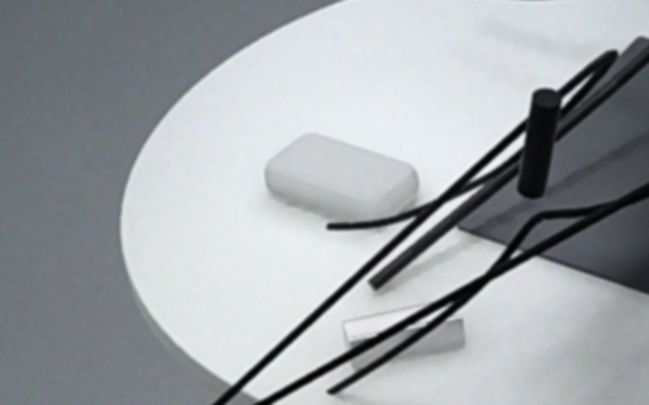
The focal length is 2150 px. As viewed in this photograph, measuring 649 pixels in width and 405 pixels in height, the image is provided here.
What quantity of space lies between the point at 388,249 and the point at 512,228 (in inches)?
9.06

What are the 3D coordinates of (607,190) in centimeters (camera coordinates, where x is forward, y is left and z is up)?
(139.8, -18.4, 0.8)

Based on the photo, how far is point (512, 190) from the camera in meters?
1.41

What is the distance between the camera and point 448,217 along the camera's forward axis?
1353 mm

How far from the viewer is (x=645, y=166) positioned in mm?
1416

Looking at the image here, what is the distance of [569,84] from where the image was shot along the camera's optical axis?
1.12 meters

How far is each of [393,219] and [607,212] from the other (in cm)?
27.7

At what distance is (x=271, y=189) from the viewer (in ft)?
4.72

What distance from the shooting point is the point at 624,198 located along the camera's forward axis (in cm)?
100.6

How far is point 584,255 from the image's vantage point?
1342 mm

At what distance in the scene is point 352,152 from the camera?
143.3 centimetres

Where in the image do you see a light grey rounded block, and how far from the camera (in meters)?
(320,168), 1.421 meters

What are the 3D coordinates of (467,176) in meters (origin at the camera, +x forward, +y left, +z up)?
(1.140, -0.076, 0.014)

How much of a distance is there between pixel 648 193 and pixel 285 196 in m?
0.47

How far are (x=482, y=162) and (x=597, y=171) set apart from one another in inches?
11.72
